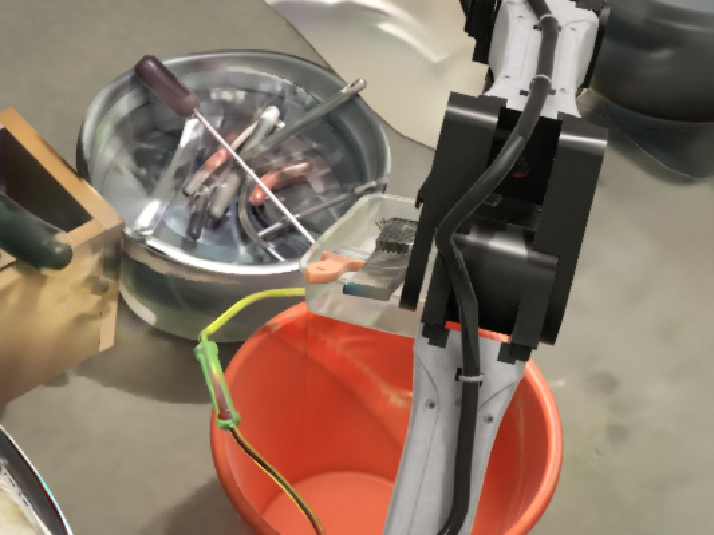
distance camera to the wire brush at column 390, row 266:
5 feet
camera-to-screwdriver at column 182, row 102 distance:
6 feet
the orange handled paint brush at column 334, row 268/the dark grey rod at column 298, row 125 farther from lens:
the dark grey rod
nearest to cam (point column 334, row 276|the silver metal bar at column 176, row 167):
point column 334, row 276
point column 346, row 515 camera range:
6 feet
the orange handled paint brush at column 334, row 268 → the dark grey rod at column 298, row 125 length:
2 feet
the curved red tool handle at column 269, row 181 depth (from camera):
6 feet
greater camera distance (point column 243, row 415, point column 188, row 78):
point column 188, row 78
